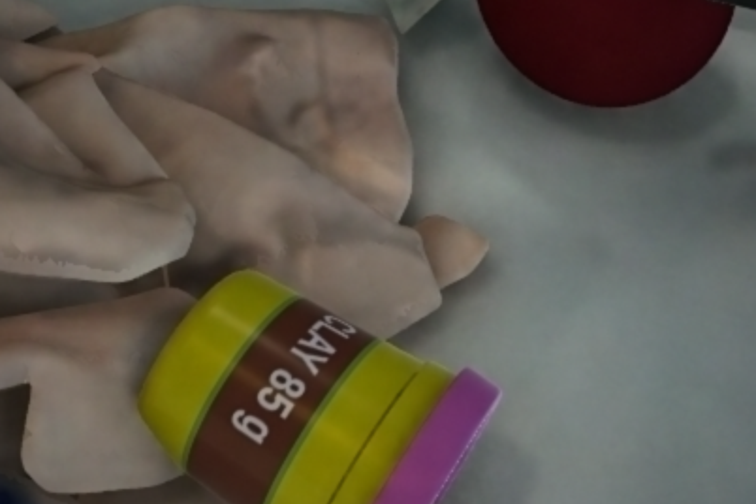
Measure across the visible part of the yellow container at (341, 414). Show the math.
Real size ~ 4.6 cm
Edge pixels: (167, 340), (388, 477)
Size in the image = sqrt((388 - 167)**2 + (477 - 340)**2) = 260 px
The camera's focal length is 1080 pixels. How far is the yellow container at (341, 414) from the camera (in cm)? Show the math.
Distance from the camera = focal length * real size / size in the image = 1080 * 4.6 / 260 = 19.1 cm
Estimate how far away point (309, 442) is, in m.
0.184
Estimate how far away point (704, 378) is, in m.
0.262
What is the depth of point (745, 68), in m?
0.337
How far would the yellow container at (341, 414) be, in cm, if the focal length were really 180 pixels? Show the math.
Distance from the camera = focal length * real size / size in the image = 180 * 4.6 / 260 = 3.2 cm
